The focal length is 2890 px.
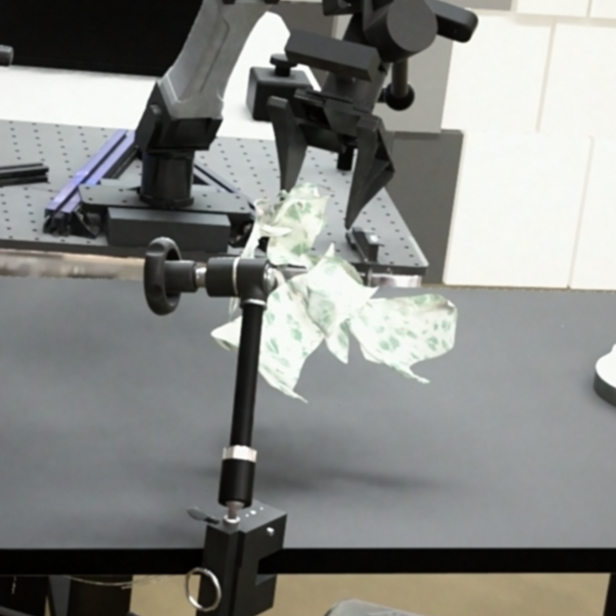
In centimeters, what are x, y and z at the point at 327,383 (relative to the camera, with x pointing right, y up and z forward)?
(2.0, -8.0, 307.3)

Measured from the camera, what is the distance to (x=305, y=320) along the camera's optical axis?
2.862m

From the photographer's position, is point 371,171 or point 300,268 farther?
point 300,268

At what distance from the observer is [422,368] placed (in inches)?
123.89

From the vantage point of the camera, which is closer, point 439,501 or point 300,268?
point 439,501

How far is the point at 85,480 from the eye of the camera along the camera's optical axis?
2767mm

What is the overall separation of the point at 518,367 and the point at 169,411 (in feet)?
1.456

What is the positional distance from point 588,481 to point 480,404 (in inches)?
7.90

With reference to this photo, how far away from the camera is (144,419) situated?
292.2cm

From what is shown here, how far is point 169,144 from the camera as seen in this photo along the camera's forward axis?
3.334 meters

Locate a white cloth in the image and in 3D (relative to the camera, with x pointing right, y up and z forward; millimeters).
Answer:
(319, 293), at (12, 14, 2833)

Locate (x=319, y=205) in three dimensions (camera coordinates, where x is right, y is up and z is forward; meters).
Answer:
(0.012, 0.101, 2.842)

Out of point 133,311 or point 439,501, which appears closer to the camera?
point 439,501

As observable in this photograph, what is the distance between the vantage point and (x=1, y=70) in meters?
4.007

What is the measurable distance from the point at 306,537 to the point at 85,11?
4.807ft

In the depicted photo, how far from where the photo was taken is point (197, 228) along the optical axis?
3.350m

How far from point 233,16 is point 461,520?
0.699m

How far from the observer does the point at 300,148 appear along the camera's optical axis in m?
2.933
